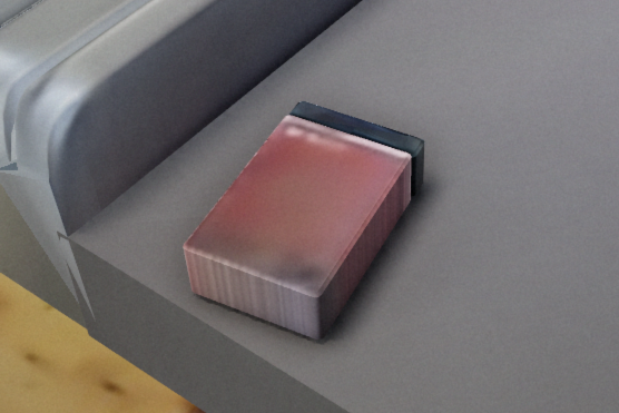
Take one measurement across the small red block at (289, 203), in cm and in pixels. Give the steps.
Physical size ~ 2.8 cm
Edges: (240, 172), (374, 258)
Apparent size = sqrt((374 - 240)**2 + (258 - 172)**2) = 159 px
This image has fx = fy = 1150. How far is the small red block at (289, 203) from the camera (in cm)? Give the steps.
Depth = focal length * physical size / apparent size = 1150 * 2.8 / 159 = 20.3 cm
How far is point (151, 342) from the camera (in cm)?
21.6
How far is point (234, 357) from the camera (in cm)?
19.9
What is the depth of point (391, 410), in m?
0.19
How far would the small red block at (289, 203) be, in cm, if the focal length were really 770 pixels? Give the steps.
Depth = focal length * physical size / apparent size = 770 * 2.8 / 159 = 13.6 cm
